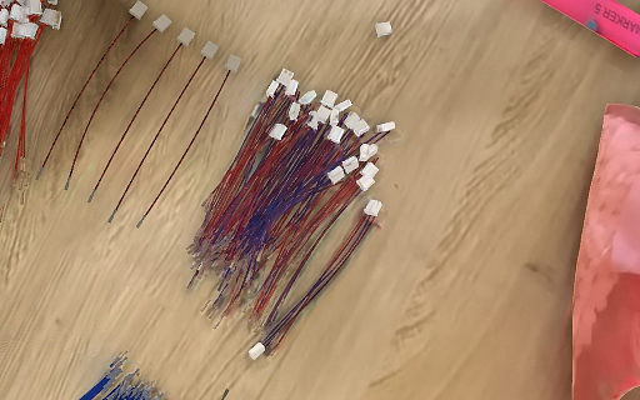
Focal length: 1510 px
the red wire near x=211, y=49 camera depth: 0.947 m
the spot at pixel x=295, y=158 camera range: 0.942 m
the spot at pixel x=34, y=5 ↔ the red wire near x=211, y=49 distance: 0.113 m
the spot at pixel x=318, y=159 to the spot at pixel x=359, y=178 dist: 0.029 m
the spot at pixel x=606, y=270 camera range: 0.918 m
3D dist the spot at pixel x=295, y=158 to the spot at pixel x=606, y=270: 0.204 m
